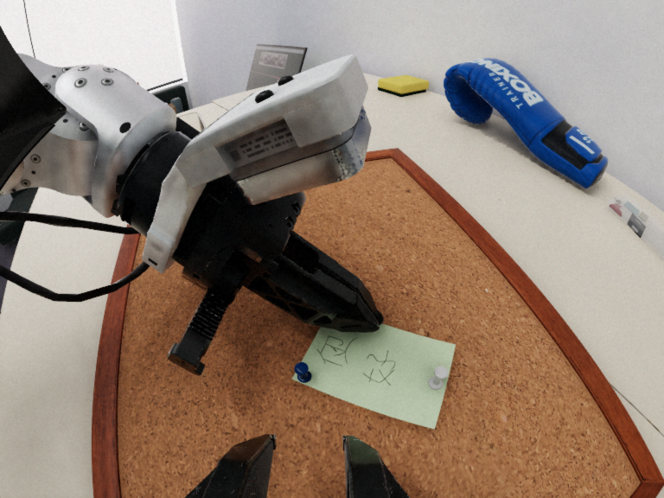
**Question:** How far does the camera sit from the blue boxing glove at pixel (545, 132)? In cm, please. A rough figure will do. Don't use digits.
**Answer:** thirty-three centimetres

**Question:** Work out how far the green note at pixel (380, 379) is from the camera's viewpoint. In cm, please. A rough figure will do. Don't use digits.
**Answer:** fifteen centimetres

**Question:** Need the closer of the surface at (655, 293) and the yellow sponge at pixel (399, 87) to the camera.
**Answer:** the surface at (655, 293)

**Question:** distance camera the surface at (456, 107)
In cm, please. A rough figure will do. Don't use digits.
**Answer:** forty-three centimetres

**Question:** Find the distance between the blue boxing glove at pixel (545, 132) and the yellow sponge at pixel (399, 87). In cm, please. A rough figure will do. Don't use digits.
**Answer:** thirty-one centimetres

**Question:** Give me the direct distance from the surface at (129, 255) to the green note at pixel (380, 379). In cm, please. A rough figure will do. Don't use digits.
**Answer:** twenty-one centimetres

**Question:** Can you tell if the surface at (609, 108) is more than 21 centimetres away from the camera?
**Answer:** yes

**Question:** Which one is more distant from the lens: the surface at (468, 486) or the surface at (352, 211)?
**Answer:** the surface at (352, 211)

